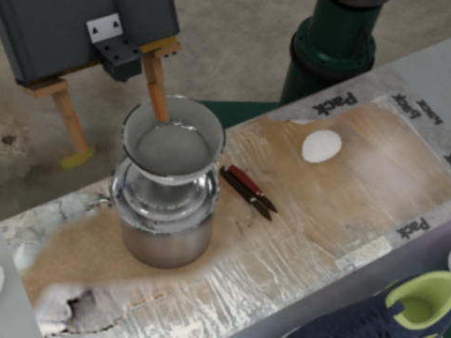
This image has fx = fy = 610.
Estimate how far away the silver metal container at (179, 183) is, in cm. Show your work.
Physical span ≈ 12.8 cm
Endpoints: (112, 171), (220, 191)
Apparent span = √((220 − 112)² + (191 − 171)²) = 110 px
Depth = focal length × physical span / apparent span = 610 × 12.8 / 110 = 71.0 cm
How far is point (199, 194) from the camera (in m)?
0.688
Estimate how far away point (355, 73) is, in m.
1.000
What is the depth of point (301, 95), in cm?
106.4
